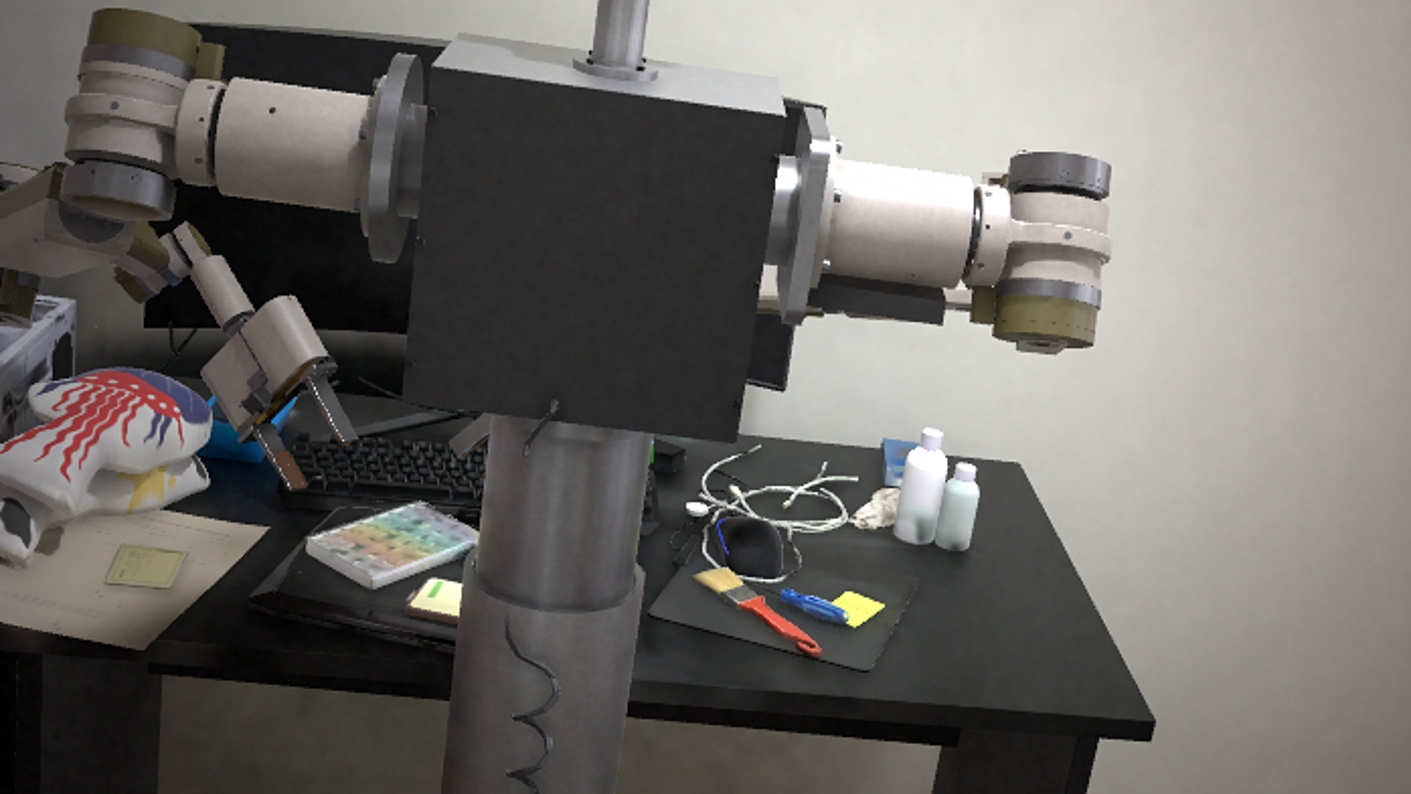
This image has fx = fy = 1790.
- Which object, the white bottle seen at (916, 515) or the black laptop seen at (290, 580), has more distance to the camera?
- the white bottle
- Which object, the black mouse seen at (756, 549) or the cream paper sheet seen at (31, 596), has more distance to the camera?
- the black mouse
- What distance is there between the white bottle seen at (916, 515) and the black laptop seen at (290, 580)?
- 0.76 metres
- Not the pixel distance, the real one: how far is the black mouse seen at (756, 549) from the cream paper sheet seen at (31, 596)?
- 0.76 metres
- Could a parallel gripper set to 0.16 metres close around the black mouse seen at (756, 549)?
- yes
